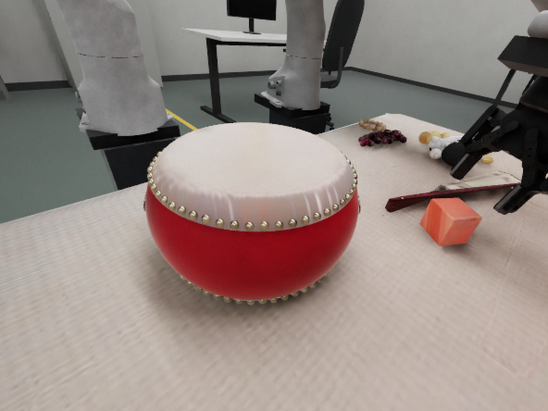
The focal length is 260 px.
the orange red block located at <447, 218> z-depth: 0.340 m
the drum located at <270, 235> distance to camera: 0.208 m
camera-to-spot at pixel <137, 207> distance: 0.407 m
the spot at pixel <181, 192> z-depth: 0.221 m
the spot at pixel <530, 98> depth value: 0.273 m
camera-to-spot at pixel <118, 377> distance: 0.223 m
